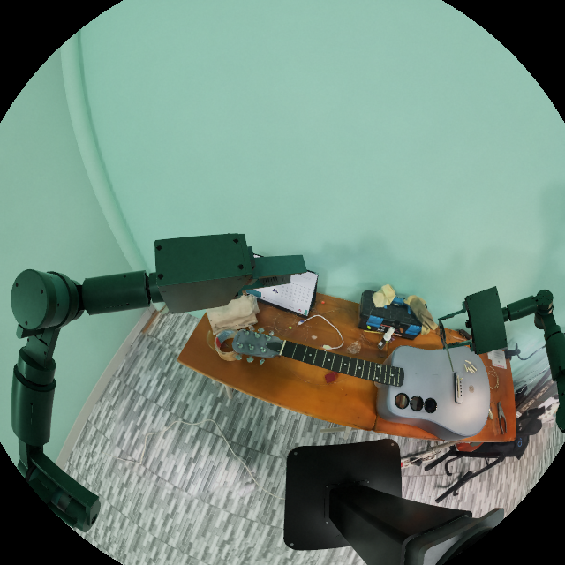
So how far away from us is the yellow cloth at pixel (387, 297) in this picture?
Its depth is about 27.6 in.
Is the yellow-beige cloth at pixel (428, 323) further back in the scene than the acoustic guitar at pixel (449, 395)? Write 1 for yes and 0 for no.
1
please estimate depth for pixel (432, 353)
Pixel (432, 353) sits about 22.5 in away.
Could you work out the distance between the yellow cloth at pixel (387, 297) and the yellow-beige cloth at pixel (428, 323)?
approx 6.8 in
